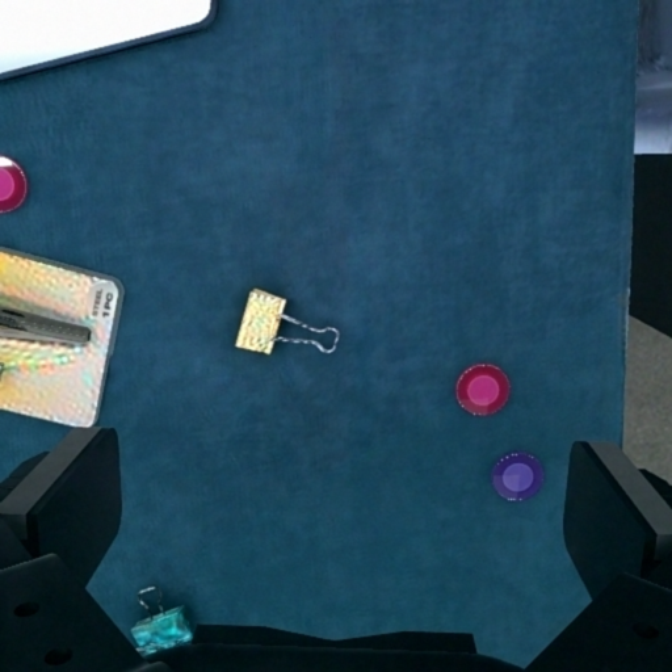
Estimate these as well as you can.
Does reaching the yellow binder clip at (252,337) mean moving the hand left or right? left
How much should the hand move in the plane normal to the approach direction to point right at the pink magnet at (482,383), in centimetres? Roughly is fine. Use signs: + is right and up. [7, -7]
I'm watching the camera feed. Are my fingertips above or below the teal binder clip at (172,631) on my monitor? Above.
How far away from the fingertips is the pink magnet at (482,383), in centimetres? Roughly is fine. 30
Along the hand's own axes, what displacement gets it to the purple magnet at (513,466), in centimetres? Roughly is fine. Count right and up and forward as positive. [10, -12, 28]
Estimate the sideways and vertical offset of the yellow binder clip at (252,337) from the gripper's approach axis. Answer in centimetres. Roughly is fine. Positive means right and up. [-5, -4]
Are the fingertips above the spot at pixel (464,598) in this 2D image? Yes.
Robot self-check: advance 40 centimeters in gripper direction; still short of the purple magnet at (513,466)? No.
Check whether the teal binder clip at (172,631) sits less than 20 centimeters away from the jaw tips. No.
